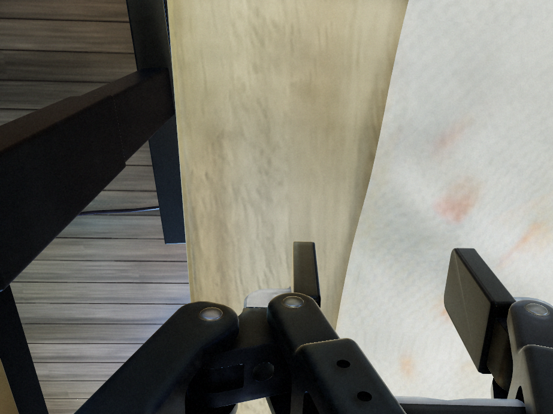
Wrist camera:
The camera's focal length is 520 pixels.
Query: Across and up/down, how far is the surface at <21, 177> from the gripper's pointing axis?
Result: 9.4 in left, 1.6 in down.
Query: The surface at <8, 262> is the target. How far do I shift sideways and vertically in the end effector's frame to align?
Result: 9.3 in left, 3.6 in down.
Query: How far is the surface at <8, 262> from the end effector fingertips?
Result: 12.7 in.
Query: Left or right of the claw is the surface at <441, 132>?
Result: Right.
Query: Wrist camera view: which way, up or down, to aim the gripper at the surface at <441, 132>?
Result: Up.
